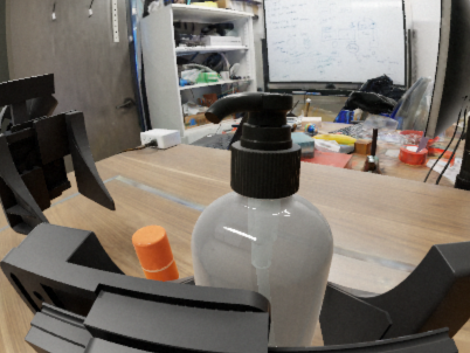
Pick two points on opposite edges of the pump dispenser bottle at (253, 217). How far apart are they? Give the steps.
True size ≈ 5.8 cm
Endpoints: (202, 212), (329, 226)
Apparent size = √((329 - 202)² + (226 - 212)²) = 128 px
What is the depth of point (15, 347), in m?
0.158
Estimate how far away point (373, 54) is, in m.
1.679
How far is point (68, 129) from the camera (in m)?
0.252
